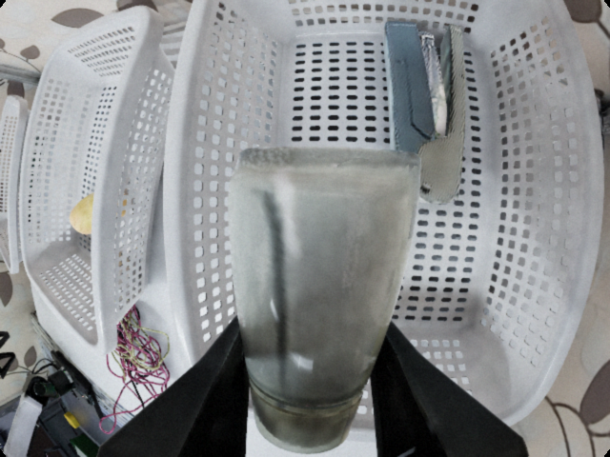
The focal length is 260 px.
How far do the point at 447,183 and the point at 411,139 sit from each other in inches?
1.54

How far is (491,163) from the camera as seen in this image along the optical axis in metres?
0.176

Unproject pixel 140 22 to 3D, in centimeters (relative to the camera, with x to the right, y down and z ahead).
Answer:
(-13.1, -16.4, 13.0)

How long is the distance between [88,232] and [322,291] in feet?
1.168

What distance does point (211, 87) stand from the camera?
0.143 meters

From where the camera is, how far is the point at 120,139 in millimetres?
153

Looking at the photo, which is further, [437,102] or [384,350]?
[437,102]

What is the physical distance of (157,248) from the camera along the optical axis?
0.276 meters

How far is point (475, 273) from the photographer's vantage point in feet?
0.627

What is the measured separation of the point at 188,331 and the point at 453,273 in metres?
0.211

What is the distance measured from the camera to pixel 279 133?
0.702 feet

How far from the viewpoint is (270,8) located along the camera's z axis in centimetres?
16.3

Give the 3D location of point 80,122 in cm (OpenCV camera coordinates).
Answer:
(-38.3, -18.1, 29.8)

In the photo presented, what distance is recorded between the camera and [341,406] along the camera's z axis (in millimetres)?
74

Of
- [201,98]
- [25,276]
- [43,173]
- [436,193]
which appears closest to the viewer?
[201,98]

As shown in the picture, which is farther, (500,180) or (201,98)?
(500,180)

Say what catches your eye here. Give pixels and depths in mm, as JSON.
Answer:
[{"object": "translucent bottle", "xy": [293, 228], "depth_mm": 61}, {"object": "white plastic basket", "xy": [510, 380], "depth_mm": 126}]
